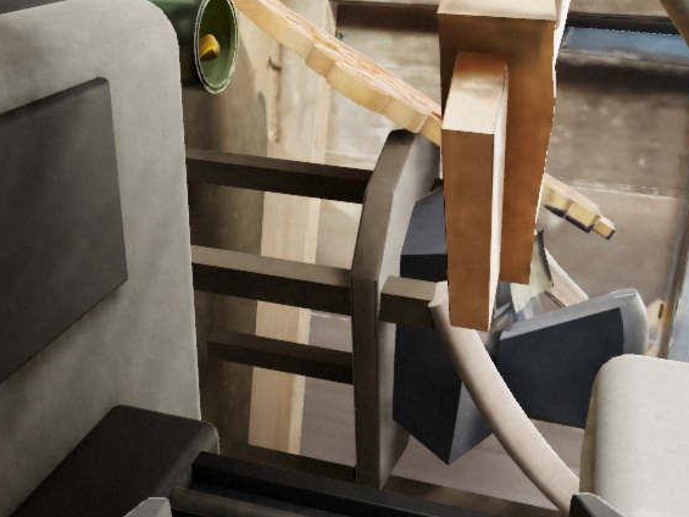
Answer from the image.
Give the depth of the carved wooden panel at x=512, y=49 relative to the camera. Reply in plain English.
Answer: I'd estimate 0.188 m.
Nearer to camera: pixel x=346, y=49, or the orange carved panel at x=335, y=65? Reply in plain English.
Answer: It's the orange carved panel at x=335, y=65.
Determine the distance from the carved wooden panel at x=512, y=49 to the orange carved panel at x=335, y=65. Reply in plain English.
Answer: Straight line: 0.650 m.
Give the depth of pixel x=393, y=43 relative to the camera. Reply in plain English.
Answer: Looks like 1.371 m.
